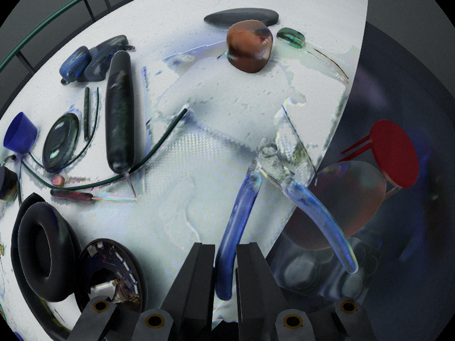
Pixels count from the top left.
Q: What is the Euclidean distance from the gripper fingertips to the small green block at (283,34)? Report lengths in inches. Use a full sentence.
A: The small green block at (283,34) is located 13.4 in from the end effector's fingertips.
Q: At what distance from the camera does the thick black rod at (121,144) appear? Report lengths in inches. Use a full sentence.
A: The image puts the thick black rod at (121,144) at a depth of 5.7 in.
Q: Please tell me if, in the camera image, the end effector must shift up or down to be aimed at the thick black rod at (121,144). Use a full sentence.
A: In my own camera frame, to point at the thick black rod at (121,144) I have to go up.
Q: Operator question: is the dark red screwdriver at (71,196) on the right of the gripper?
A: No.
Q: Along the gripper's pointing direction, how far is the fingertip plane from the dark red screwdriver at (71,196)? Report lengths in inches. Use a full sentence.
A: Looking down the gripper's axis, the fingertips are behind the dark red screwdriver at (71,196) by 2.0 in.
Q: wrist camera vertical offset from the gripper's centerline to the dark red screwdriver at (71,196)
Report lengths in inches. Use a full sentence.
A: The up/down offset of the dark red screwdriver at (71,196) from the tool axis, in the gripper's own frame, is 0.8 in up.
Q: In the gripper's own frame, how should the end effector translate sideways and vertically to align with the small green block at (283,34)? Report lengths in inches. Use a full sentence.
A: In gripper coordinates, pointing the fingers straight at the small green block at (283,34) calls for a shift of 3.9 in right and 10.6 in up.
